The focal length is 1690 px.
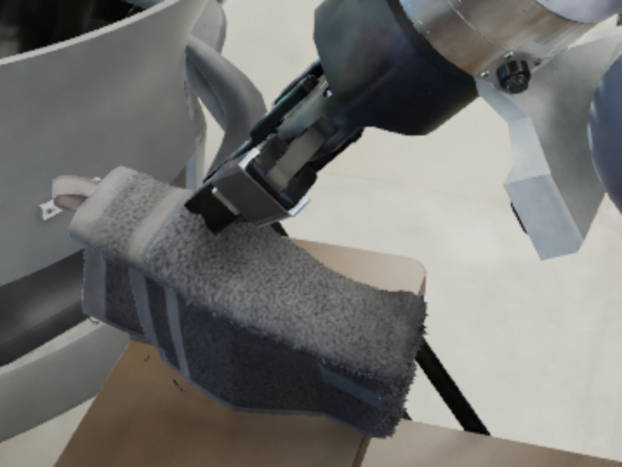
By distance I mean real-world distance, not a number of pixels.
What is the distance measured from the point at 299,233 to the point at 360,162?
0.795 feet

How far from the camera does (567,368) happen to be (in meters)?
2.350

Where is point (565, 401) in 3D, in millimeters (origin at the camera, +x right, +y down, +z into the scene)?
(345, 229, 2289)

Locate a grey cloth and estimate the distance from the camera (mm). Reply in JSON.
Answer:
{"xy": [334, 337], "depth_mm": 790}

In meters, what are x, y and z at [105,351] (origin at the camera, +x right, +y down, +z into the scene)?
(-0.192, 0.110, 1.597)

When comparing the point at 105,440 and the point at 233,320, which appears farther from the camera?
the point at 105,440

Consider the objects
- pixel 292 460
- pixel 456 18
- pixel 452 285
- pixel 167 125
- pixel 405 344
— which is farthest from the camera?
pixel 452 285

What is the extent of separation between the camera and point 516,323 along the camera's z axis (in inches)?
95.92

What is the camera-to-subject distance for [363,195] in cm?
271.6

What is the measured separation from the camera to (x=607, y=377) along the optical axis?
2.337 meters

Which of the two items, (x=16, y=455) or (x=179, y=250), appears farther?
(x=16, y=455)

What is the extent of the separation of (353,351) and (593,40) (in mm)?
180

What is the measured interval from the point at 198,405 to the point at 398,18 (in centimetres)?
33.2

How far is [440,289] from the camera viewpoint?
98.55 inches

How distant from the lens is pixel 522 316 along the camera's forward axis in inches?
96.50

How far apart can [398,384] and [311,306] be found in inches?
2.51

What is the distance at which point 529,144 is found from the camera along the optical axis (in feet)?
2.196

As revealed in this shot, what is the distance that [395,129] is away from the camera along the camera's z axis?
0.705 metres
